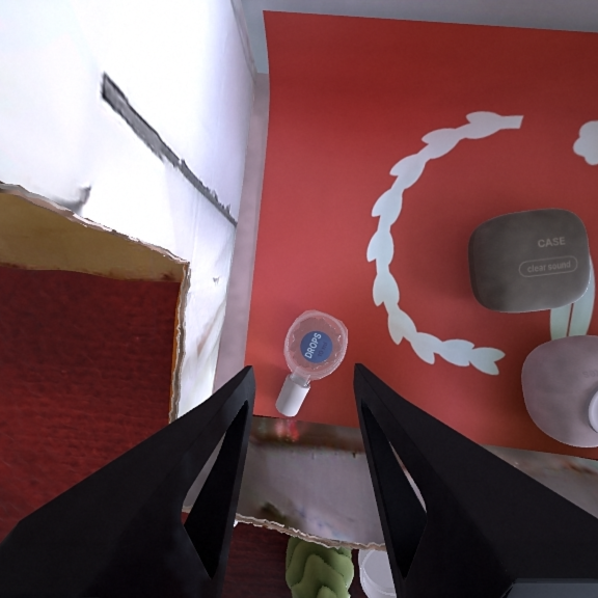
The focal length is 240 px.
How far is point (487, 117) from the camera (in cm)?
12.7
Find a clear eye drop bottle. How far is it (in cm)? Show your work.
Location: (327, 341)
Edge pixels: (296, 382), (330, 315)
Size in pixels = sqrt((330 - 296)^2 + (382 - 315)^2) = 75 px
Real size ≈ 4.0 cm
Depth = focal length * real size / size in pixels = 240 * 4.0 / 75 = 12.8 cm
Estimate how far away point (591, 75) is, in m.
0.111
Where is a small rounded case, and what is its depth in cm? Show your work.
Location: (525, 260)
Edge pixels: (523, 210), (534, 311)
Size in pixels = sqrt((534 - 523)^2 + (311 - 210)^2) = 102 px
Real size ≈ 4.9 cm
Depth = focal length * real size / size in pixels = 240 * 4.9 / 102 = 11.5 cm
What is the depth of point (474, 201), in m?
0.133
